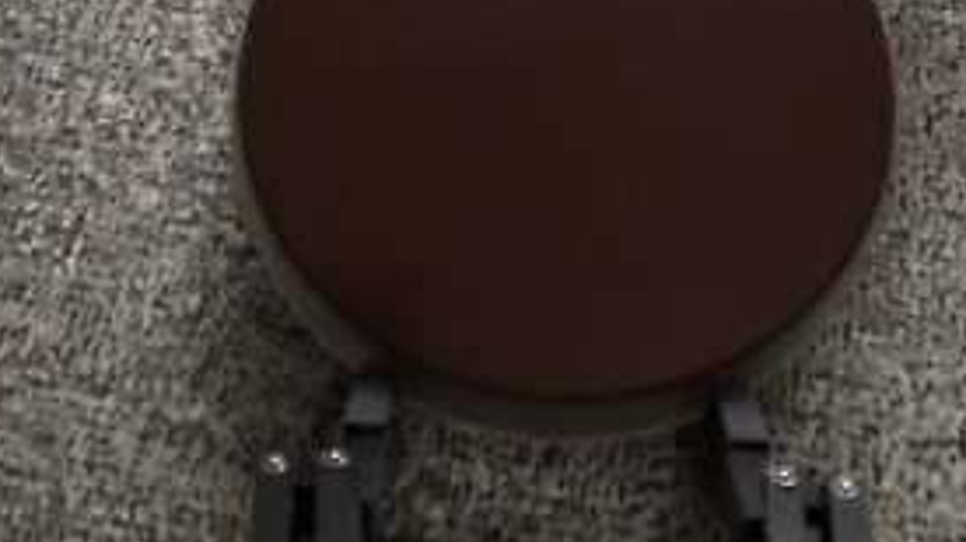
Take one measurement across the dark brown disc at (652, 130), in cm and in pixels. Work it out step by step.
True size: about 14.0 cm
Endpoints: (234, 78), (892, 160)
Size in pixels = sqrt((892 - 234)^2 + (160 - 78)^2) = 663 px
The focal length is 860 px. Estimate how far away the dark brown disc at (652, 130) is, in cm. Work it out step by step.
Depth = focal length * true size / size in pixels = 860 * 14.0 / 663 = 18.2 cm
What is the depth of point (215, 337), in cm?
18.9
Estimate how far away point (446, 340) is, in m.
0.17
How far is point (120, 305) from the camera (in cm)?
19.2
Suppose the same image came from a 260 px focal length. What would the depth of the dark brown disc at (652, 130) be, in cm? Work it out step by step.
Depth = focal length * true size / size in pixels = 260 * 14.0 / 663 = 5.5 cm
